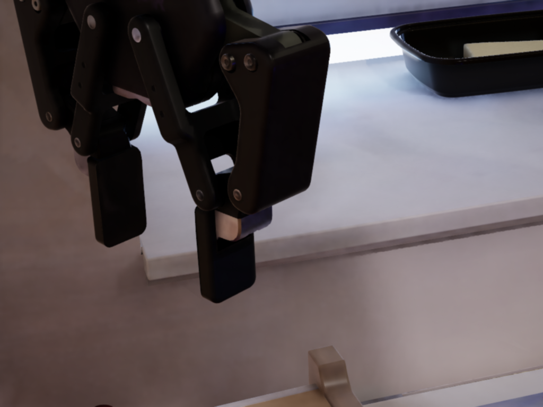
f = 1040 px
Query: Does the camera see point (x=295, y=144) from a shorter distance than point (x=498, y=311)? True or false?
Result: True.
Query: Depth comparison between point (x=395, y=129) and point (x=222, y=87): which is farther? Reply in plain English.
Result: Of the pair point (x=395, y=129) and point (x=222, y=87), the one farther out is point (x=395, y=129).
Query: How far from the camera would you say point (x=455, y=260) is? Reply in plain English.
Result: The z-distance from the camera to point (x=455, y=260) is 831 millimeters.
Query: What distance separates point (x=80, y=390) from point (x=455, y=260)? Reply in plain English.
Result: Measured in 3D, the distance from point (x=80, y=390) to point (x=455, y=260) is 308 millimeters.
